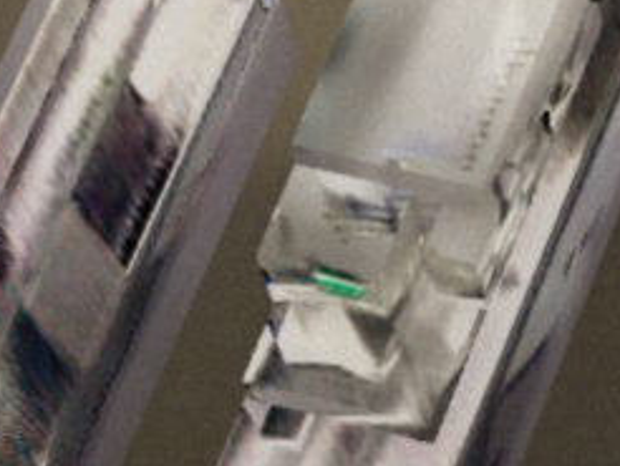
(1) At what distance from the camera does the surface at (384, 326) appear, in m?
Solution: Roughly 2.41 metres
(2) At what distance from the camera does the surface at (429, 222) appear, in m?
Solution: Roughly 2.48 metres
(3) At what distance from the camera does the surface at (404, 285) appear, in m?
Solution: Roughly 2.43 metres
(4) At what distance from the camera does the surface at (391, 411) appear, in m?
Solution: Roughly 2.42 metres
(5) At what distance from the camera does the surface at (439, 426) appear, in m?
Solution: Roughly 2.44 metres
(6) At what distance from the camera does the surface at (371, 248) appear, in m?
Solution: Roughly 2.39 metres
(7) If I'm looking through this camera, how far away is the surface at (354, 144), in m?
Solution: Roughly 2.44 metres
(8) How far does the surface at (371, 248) sit from the surface at (404, 285), in m?
Solution: Roughly 0.04 metres
